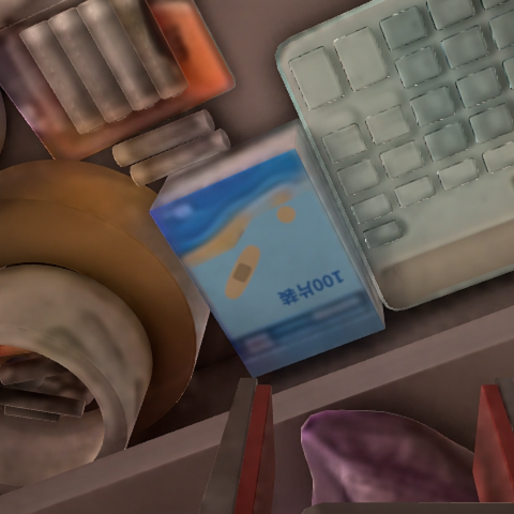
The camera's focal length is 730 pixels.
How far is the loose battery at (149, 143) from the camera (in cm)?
34.1
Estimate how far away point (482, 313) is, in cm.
34.0
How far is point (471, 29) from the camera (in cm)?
30.8
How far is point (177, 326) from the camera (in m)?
0.34
